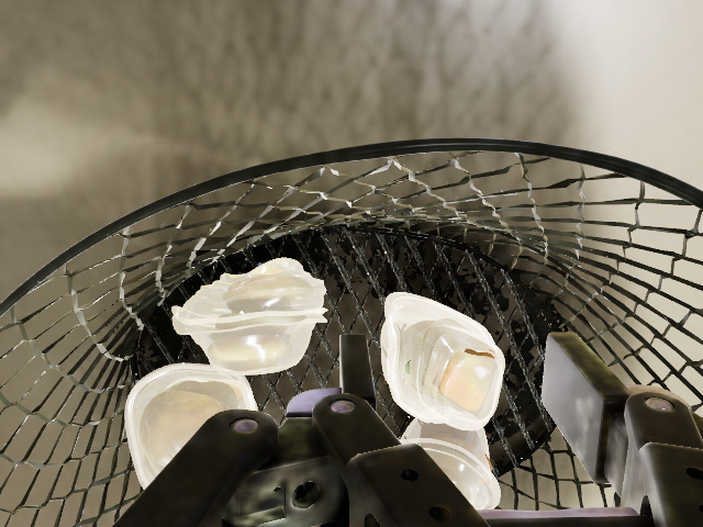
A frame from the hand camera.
Please verify whether the lens is less than 0.3m from the black wire basket at x=250, y=243.

Yes.

Estimate the distance between the camera and the small packet at x=457, y=376. Give it in m.

About 0.188m.

Estimate the camera's range to point x=610, y=64. Give it in m.

About 0.199m.

Find the distance between point x=224, y=265 and the camera. Give it in m.

About 0.208m.

What's the depth of point x=687, y=30 in this frame? Give it in m.

About 0.197m.

How much distance separates the camera from point x=65, y=19? Give it in m.

About 0.191m.

